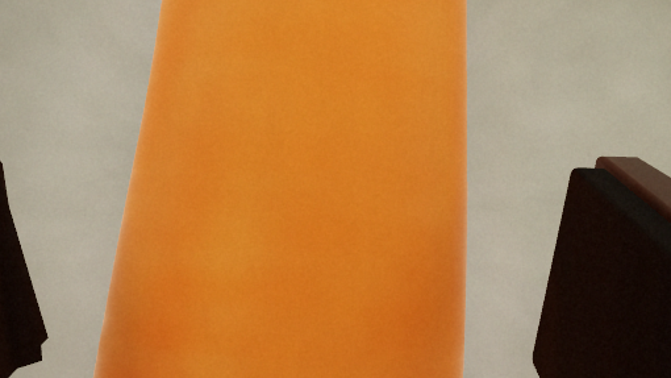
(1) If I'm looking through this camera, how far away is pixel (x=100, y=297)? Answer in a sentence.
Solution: Its depth is about 11 centimetres.
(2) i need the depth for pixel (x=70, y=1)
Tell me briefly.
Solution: 11 centimetres or so.
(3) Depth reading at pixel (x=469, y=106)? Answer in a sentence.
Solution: It's about 11 centimetres away.
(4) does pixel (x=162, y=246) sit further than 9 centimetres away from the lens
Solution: Nope.
